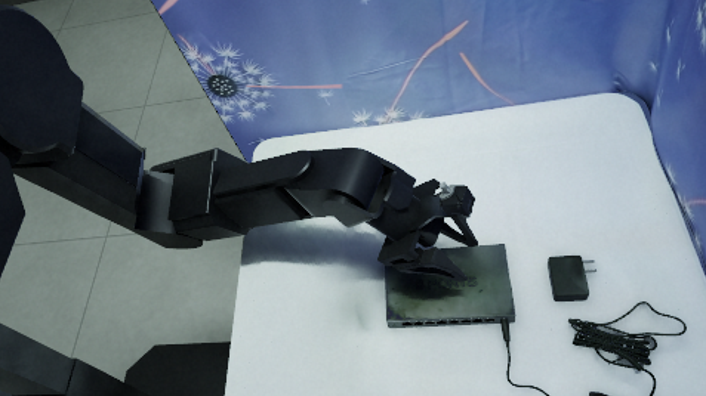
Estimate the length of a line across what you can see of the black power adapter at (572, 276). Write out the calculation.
Real size ≈ 5.7 cm
Endpoints: (572, 255), (572, 301)
Size in pixels = 301 - 255 = 46 px
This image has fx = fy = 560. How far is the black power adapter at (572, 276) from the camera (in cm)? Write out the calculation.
Depth = focal length × real size / size in pixels = 560 × 5.7 / 46 = 69.4 cm
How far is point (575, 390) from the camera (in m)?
0.63
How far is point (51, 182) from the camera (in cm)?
57.1
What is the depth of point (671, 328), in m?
0.64
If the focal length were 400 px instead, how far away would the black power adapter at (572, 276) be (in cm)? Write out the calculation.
Depth = focal length × real size / size in pixels = 400 × 5.7 / 46 = 49.6 cm
